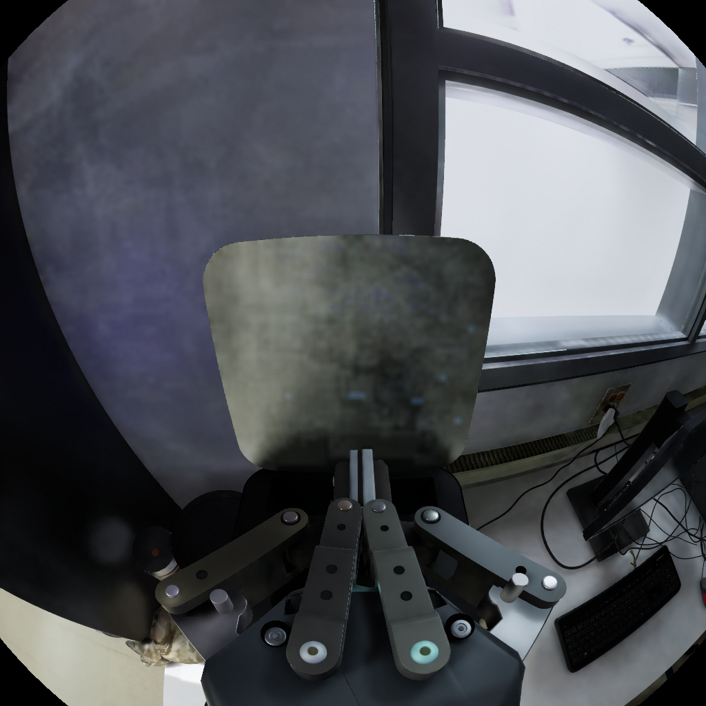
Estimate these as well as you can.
<question>What's the depth of the black keyboard at (x=568, y=624) in this frame? Use a full sentence.</question>
<answer>In this image, the depth of the black keyboard at (x=568, y=624) is roughly 377 mm.</answer>
<question>Tell me if the wall outlet at (x=611, y=395) is nearer to the camera than 1000 mm. (Y/N)</question>
<answer>Y.</answer>
<question>Find how much deeper the surface at (x=44, y=361) is than the surface at (x=106, y=192) in this image. Use a full sentence.</question>
<answer>The surface at (x=44, y=361) is farther from the camera than the surface at (x=106, y=192) by 40 mm.</answer>
<question>From where this photo was taken, how far away is the surface at (x=77, y=291)? Tell me briefly.</question>
<answer>The depth at the surface at (x=77, y=291) is 272 mm.</answer>
<question>Are the camera and the surface at (x=536, y=357) more than 700 mm apart? (Y/N)</question>
<answer>N.</answer>
<question>Does the camera see the surface at (x=351, y=422) at a greater distance than the surface at (x=116, y=422)? (Y/N)</question>
<answer>N.</answer>
<question>Can you tell how far the surface at (x=569, y=383) is from the camera? Use a full sentence.</question>
<answer>From where the picture was taken, the surface at (x=569, y=383) is about 603 mm away.</answer>
